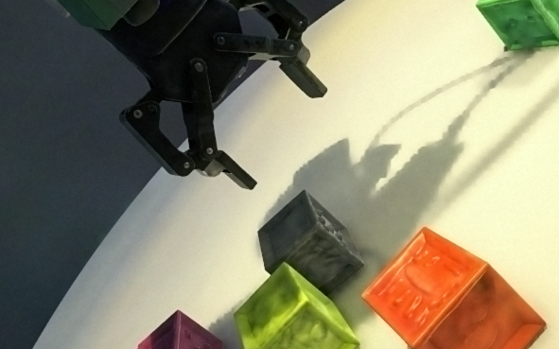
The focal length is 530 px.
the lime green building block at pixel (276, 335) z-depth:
13.2 inches.
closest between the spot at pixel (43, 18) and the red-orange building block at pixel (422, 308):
The red-orange building block at pixel (422, 308).
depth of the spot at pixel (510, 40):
17.5 inches.
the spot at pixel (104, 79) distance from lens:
44.5 inches.
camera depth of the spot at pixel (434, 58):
21.3 inches.
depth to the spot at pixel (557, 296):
11.0 inches.
